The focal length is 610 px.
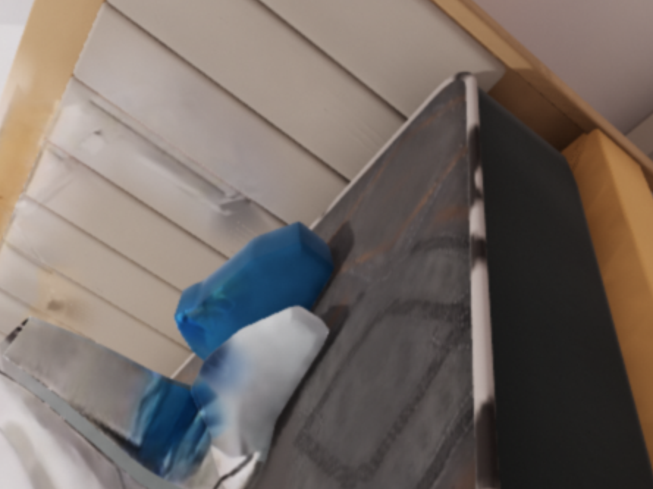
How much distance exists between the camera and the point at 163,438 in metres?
0.711

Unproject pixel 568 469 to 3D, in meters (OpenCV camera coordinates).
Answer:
(0.183, 0.170, 0.447)

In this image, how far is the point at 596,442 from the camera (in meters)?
0.490

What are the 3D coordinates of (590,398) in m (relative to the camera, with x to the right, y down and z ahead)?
(0.234, 0.137, 0.526)

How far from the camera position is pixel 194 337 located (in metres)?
0.859

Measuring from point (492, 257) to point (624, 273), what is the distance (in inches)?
9.15

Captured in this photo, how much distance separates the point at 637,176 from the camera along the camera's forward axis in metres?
0.892

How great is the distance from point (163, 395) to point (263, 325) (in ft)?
0.478

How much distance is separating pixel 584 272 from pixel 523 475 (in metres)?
0.337

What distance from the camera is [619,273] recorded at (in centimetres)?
70.7

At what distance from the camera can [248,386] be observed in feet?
2.380

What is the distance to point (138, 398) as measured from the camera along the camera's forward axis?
72.2 centimetres

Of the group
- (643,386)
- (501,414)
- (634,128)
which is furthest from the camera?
(634,128)

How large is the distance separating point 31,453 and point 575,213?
706 millimetres

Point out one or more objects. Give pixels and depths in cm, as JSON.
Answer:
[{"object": "white block", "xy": [254, 361], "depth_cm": 73.1}, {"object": "white grey shopping bag", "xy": [87, 444], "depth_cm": 67.3}]

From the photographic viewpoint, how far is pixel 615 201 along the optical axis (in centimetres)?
78.5

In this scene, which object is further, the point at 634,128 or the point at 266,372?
the point at 634,128

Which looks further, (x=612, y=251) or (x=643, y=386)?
(x=612, y=251)
